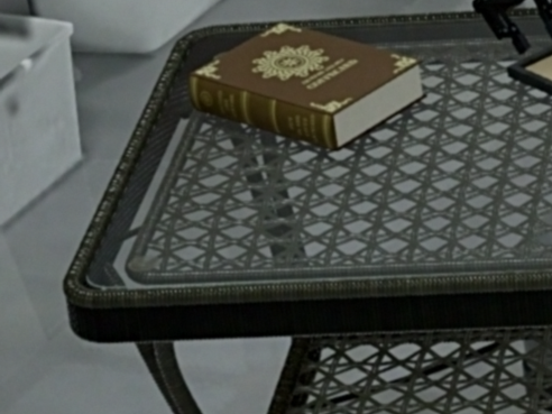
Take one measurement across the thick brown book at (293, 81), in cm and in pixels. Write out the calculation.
Physical size ≈ 23.1 cm
Edges: (212, 60), (402, 111)
Size in pixels = √((402 - 212)² + (111 - 60)²) = 197 px
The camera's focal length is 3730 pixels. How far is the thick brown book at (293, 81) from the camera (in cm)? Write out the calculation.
Distance = focal length · physical size / size in pixels = 3730 · 23.1 / 197 = 437.4 cm
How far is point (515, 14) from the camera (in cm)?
430.3
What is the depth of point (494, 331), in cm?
431.9
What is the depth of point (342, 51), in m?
4.15
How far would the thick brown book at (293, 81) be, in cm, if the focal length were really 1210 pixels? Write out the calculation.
Distance = focal length · physical size / size in pixels = 1210 · 23.1 / 197 = 141.9 cm
